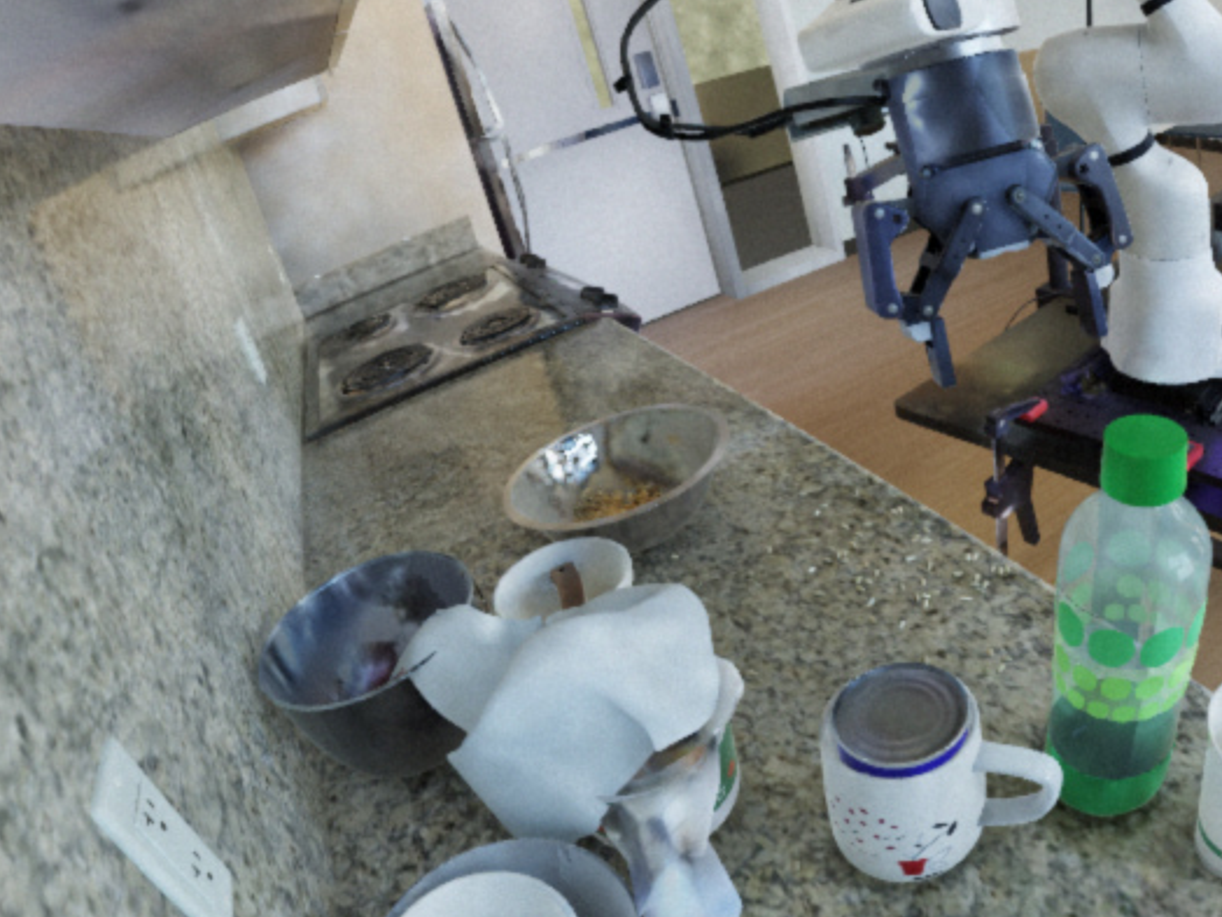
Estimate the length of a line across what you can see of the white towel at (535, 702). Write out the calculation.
True size ≈ 18.4 cm
Opposite edges: (457, 771), (675, 583)
Size in pixels = √((675 − 457)² + (771 − 583)²) = 288 px
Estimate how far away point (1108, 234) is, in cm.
39.1
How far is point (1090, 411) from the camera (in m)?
0.886
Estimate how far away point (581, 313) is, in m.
1.550
